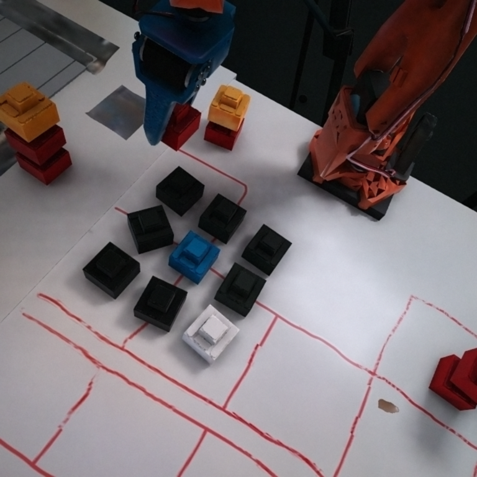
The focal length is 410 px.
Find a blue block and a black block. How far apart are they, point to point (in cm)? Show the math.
Blue block: at (192, 249), depth ≈ 34.2 cm
Black block: at (99, 271), depth ≈ 32.8 cm
Difference in the image plane ≈ 7.5 cm
Depth difference = 34.2 − 32.8 = 1.4 cm
Distance = √(difference in the image plane² + depth difference²) = √(7.5² + 1.4²) = 7.6 cm
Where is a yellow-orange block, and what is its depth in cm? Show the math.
Location: (26, 110)
Edges: (13, 130), (41, 93)
Size in the image = √((41 − 13)² + (130 − 93)²) = 46 px
Actual size ≈ 3.7 cm
Depth = focal length × actual size ÷ size in the image = 410 × 3.7 ÷ 46 = 33.0 cm
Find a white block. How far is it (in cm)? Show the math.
Location: (212, 327)
Edges: (195, 350), (224, 317)
Size in the image = √((224 − 195)² + (350 − 317)²) = 44 px
Actual size ≈ 3.6 cm
Depth = focal length × actual size ÷ size in the image = 410 × 3.6 ÷ 44 = 33.5 cm
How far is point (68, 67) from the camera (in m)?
0.439
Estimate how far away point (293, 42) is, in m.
1.708
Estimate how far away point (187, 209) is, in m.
0.389
